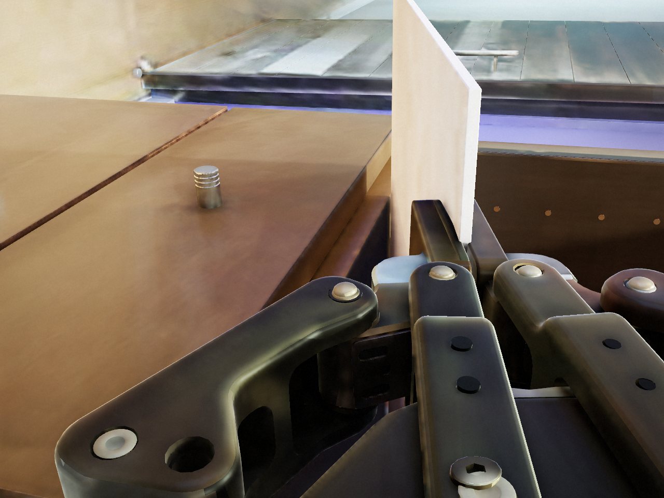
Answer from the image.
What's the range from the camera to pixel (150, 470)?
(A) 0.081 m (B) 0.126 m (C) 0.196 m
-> (A) 0.081 m
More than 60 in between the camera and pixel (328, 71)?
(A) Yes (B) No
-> (A) Yes
